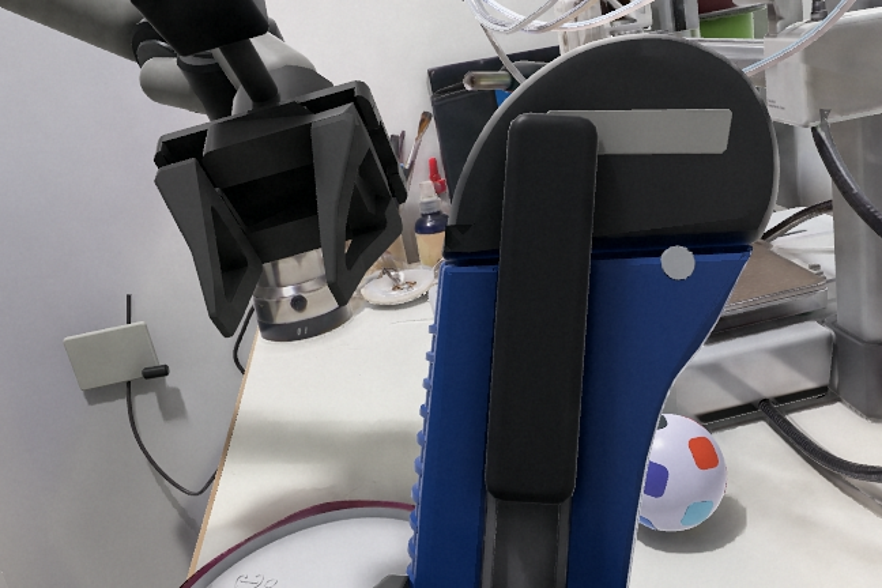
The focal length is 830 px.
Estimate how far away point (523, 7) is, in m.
1.063
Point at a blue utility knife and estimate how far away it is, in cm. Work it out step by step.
Location: (570, 297)
Endpoints: (439, 271), (686, 366)
Span in pixels = √((686 − 439)² + (366 − 271)²) = 265 px
True span ≈ 3.3 cm
Distance = focal length × true span / span in pixels = 830 × 3.3 / 265 = 10.3 cm
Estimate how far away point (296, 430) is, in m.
0.700
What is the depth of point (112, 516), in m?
1.148
